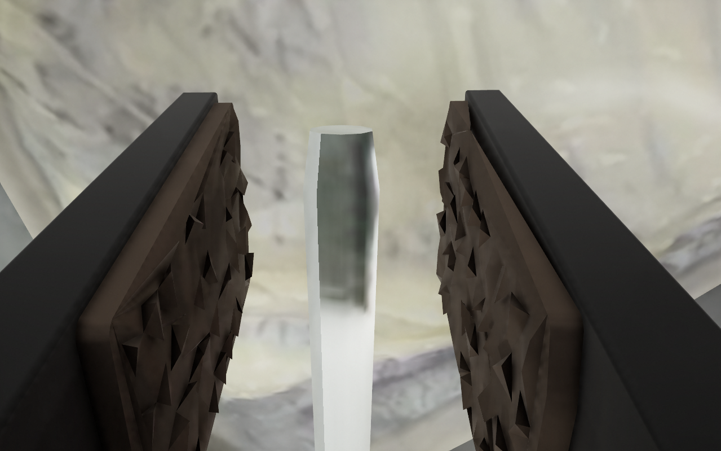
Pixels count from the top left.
- Can you tell me which is farther away, the spot at (x=166, y=18) or the long white utensil near (x=347, y=201)?
- The spot at (x=166, y=18)
- what depth is the spot at (x=257, y=52) at
[centimeters]
- 18.6 cm
- i need the depth for the spot at (x=65, y=27)
[centimeters]
- 18.3 cm
- Is the spot at (x=447, y=301) set back farther from the camera than the spot at (x=550, y=106)?
- No
- Please report the distance between the lens and the spot at (x=477, y=103). [centimeters]
- 7.3 cm
